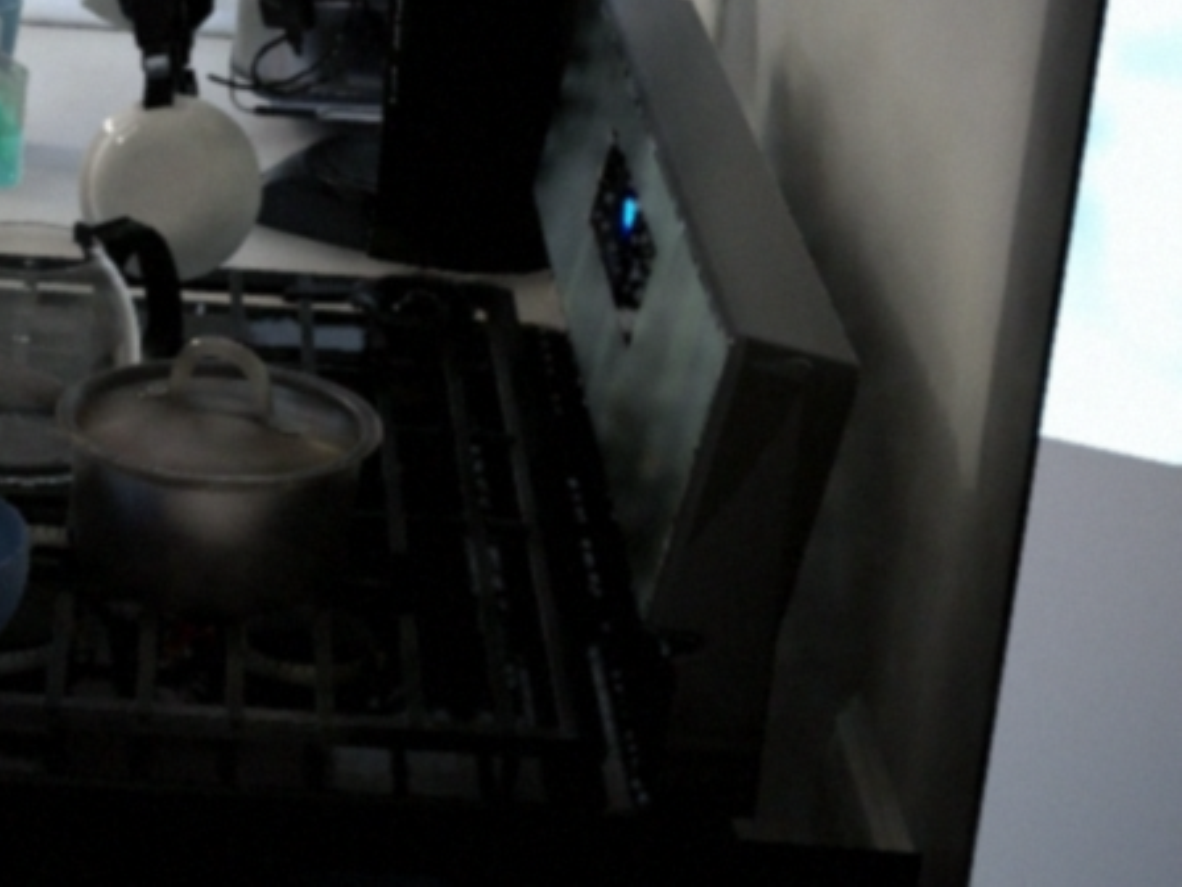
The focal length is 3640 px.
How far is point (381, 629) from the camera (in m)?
2.30
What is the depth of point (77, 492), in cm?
217.0
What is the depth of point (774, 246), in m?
2.11
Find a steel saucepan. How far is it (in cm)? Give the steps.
Position in the image: (241, 534)
Edge pixels: (74, 524), (348, 544)
Span in pixels = √((348 − 74)² + (544 − 524)²) = 275 px
Real span ≈ 16.4 cm
Depth = focal length × real span ÷ span in pixels = 3640 × 16.4 ÷ 275 = 217.1 cm
